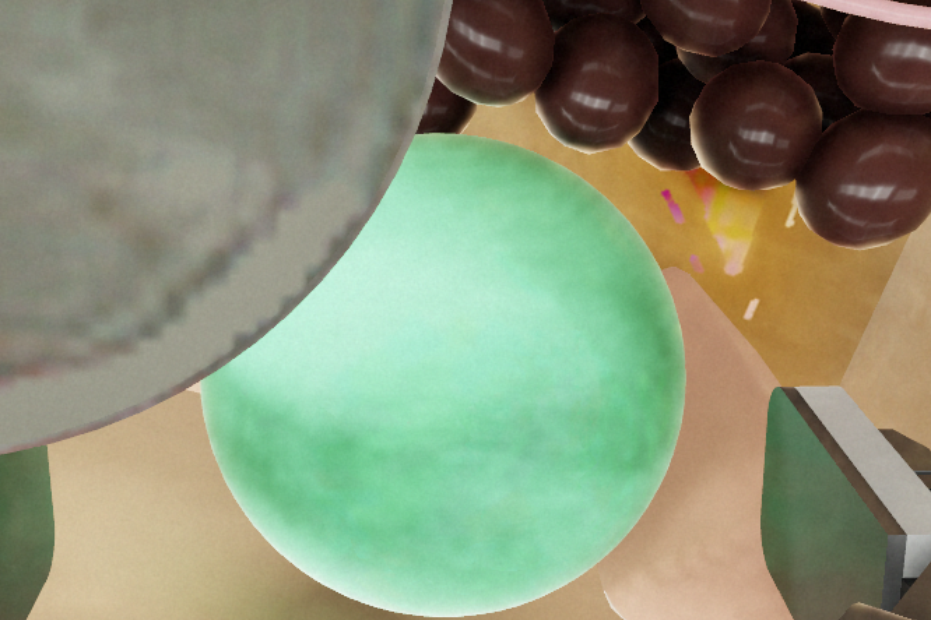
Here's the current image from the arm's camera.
[request] Are my fingertips within 4 cm of the dark grapes at [815, 99]? True or false?
[reply] False.
[request] Measure how far the surface at [667, 317] is from the gripper's fingertips. (in centimetres)
[reply] ~3.8 cm.
[request] How far is the surface at [872, 228] from the fingertips, broken down into sideways, up-down and forward-back (centimetres)?
[reply] 6.1 cm right, 2.0 cm up and 2.6 cm forward.
[request] How far are you from the surface at [687, 619]? Measure from the fingertips. (in centimetres)
[reply] ~4.4 cm.
